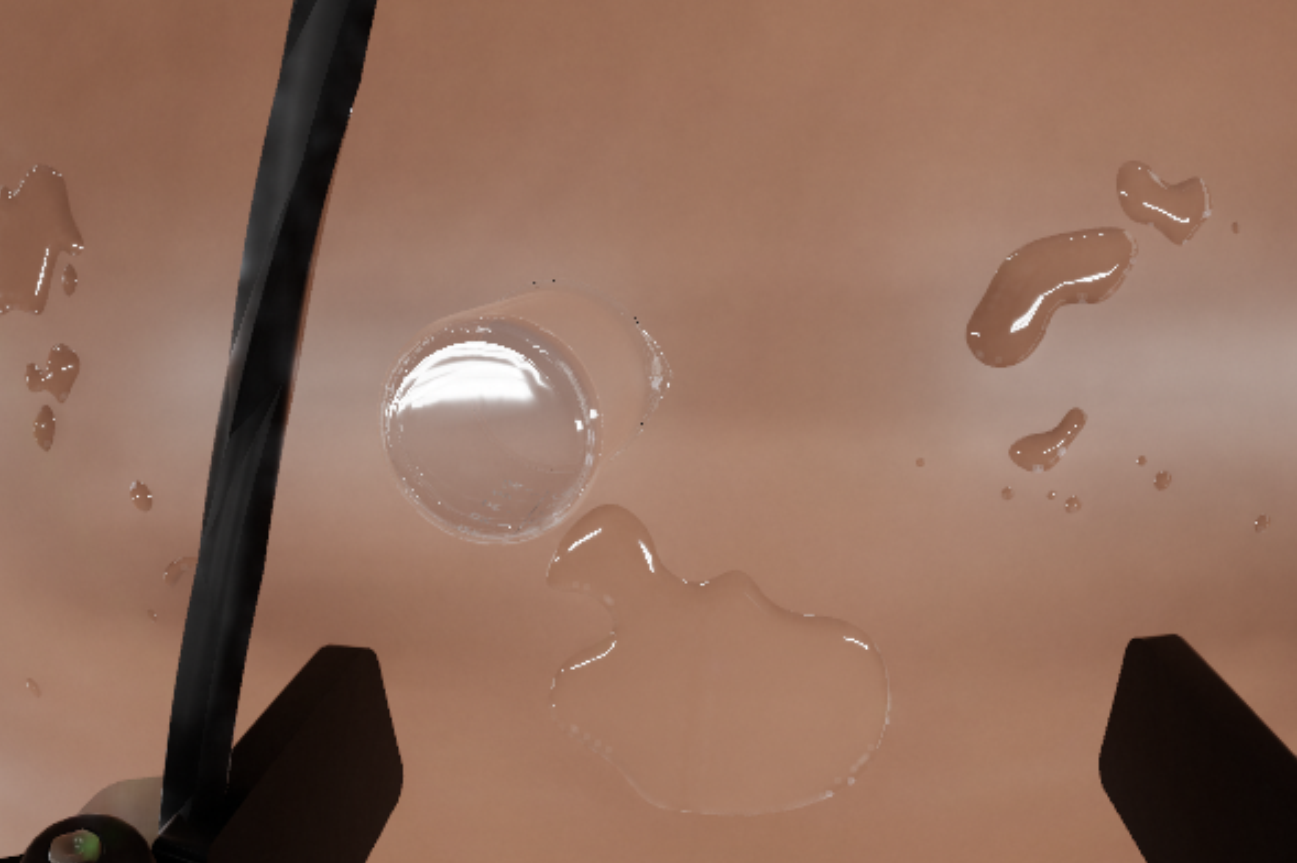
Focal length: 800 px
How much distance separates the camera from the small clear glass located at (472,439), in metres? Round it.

0.13 m.

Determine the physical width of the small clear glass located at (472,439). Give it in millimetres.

40 mm.

